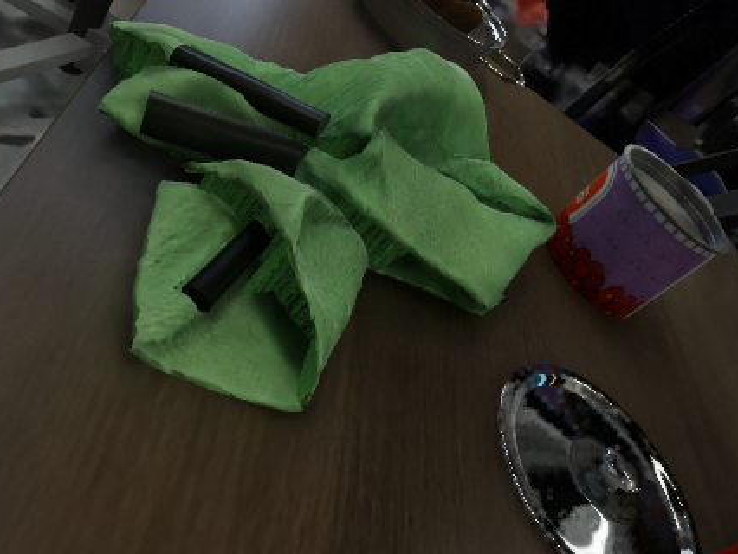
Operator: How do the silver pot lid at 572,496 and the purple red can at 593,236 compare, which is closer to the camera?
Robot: The silver pot lid.
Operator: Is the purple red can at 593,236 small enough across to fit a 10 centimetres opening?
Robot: Yes.
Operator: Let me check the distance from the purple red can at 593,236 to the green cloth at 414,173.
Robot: 12.5 centimetres.
